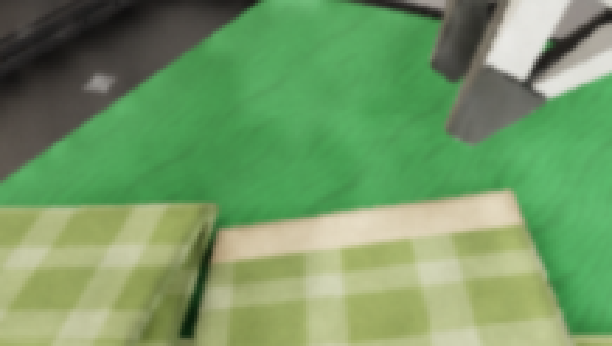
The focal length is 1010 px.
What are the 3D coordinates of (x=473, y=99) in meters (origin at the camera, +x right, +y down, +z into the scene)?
(0.053, -0.023, 0.320)

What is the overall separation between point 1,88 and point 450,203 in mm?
405

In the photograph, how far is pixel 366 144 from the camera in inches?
17.18

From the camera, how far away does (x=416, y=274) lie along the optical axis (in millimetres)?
353

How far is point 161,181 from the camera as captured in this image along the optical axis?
0.43m

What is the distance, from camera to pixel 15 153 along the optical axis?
0.62m

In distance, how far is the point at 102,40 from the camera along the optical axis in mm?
724

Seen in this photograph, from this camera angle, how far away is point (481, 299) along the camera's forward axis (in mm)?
337

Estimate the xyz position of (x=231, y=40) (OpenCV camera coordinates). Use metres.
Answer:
(-0.040, -0.070, 0.531)

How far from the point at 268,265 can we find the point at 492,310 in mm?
84

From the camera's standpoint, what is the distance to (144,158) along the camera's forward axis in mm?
451

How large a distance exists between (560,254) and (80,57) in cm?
43.9

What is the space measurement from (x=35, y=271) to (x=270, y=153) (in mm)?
117

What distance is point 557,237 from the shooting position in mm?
372

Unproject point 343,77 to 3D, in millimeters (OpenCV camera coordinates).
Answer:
(18, -46, 485)

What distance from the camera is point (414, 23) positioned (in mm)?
518

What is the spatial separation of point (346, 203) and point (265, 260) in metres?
0.05

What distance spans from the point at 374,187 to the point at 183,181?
3.28 inches
